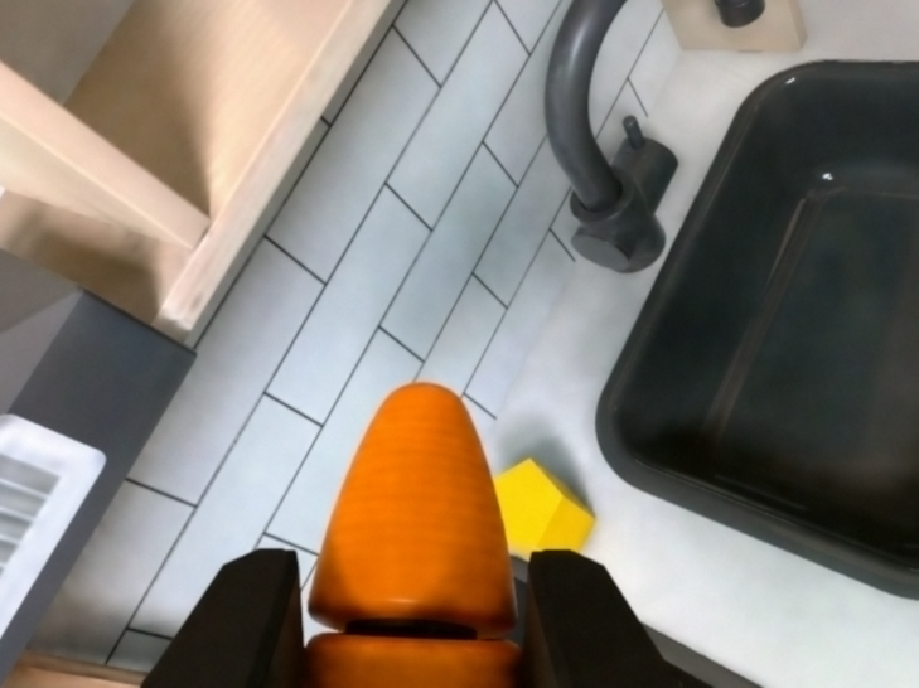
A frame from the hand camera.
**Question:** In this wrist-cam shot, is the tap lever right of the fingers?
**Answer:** Yes

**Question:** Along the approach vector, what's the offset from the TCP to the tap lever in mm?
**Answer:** 302 millimetres

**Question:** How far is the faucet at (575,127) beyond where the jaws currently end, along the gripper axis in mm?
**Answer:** 251 millimetres

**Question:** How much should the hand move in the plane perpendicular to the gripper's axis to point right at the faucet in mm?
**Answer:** Right: 64 millimetres / up: 36 millimetres

